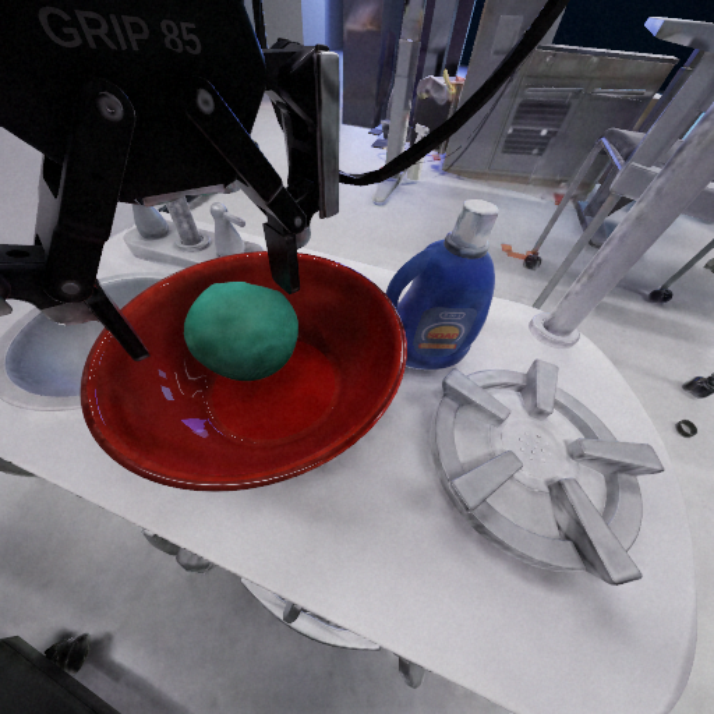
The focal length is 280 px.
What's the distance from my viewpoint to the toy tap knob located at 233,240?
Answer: 27.6 cm
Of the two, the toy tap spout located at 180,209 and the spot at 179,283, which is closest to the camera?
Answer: the spot at 179,283
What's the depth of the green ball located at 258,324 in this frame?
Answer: 14.9 cm
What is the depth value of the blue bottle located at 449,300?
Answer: 17.3 cm
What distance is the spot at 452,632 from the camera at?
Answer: 13.5 cm
